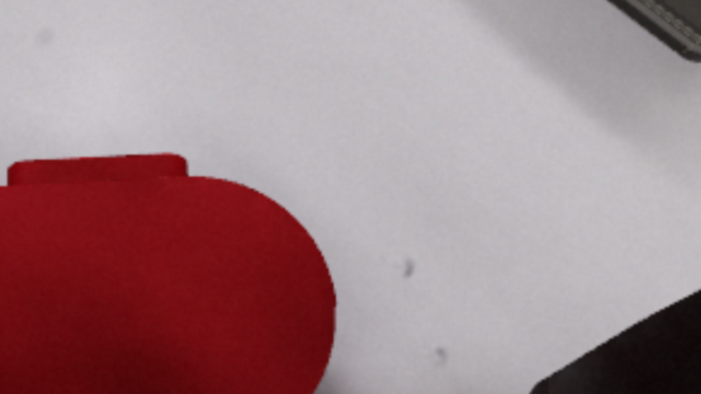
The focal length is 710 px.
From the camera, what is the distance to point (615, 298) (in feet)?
0.466

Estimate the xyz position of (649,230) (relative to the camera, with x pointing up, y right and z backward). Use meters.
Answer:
(-0.007, 0.053, -0.148)

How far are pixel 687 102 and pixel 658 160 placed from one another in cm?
1.4

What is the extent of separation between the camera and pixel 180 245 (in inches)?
3.71

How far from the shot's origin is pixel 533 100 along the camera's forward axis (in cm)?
15.2

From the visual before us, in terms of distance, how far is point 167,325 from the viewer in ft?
0.296

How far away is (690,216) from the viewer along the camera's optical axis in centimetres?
15.1

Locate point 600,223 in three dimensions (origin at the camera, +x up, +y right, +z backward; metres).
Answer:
(-0.006, 0.044, -0.146)

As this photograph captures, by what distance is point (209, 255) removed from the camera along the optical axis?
0.311 feet

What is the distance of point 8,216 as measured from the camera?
0.295 feet

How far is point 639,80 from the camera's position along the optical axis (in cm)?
15.8

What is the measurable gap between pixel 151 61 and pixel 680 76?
10.3 centimetres

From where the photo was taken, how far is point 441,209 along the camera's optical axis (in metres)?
0.140

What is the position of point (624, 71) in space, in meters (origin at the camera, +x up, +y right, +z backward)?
(0.023, 0.051, -0.158)
